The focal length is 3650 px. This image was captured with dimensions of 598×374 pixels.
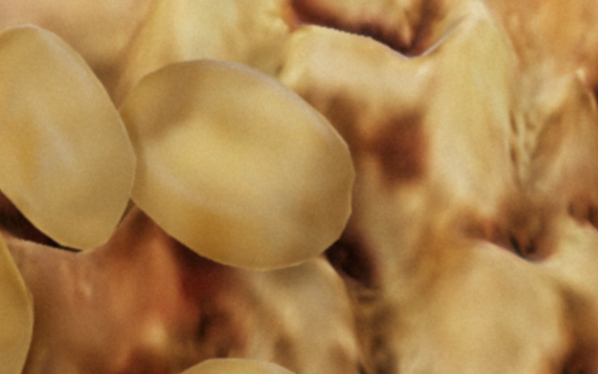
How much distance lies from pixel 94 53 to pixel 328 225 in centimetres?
4.6

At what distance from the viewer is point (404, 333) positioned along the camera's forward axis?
528 millimetres

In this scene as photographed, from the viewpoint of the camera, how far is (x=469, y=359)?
520mm

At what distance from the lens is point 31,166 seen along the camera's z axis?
49.7cm

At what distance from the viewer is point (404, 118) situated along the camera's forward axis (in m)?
0.524

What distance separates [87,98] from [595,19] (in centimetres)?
8.2

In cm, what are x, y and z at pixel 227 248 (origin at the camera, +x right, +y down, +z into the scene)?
(-1.0, 0.8, 50.2)

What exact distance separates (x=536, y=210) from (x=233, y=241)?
2.23 inches

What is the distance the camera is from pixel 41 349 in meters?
0.525

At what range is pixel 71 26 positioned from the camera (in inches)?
20.56

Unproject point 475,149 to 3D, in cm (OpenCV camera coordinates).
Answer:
(2.5, -0.5, 52.5)

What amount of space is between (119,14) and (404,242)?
5.3 cm

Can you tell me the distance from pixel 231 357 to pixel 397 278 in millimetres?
27

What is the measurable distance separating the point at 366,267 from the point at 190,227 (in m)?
0.040

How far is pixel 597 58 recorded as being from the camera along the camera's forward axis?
0.537 meters

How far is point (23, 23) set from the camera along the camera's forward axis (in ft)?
1.718

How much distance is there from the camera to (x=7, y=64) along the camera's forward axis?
503 mm

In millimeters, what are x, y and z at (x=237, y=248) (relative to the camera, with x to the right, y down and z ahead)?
(-8, 8, 502)
